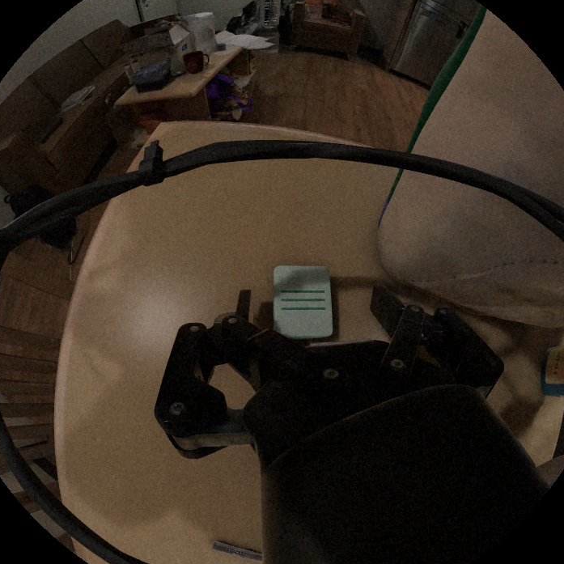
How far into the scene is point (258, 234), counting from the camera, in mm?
About 194 mm

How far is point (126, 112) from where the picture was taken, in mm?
About 886 mm

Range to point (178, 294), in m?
About 0.175 m

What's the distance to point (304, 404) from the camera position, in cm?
About 6.8 cm

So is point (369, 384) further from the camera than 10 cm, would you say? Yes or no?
No

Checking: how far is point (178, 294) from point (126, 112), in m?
About 1.445 m

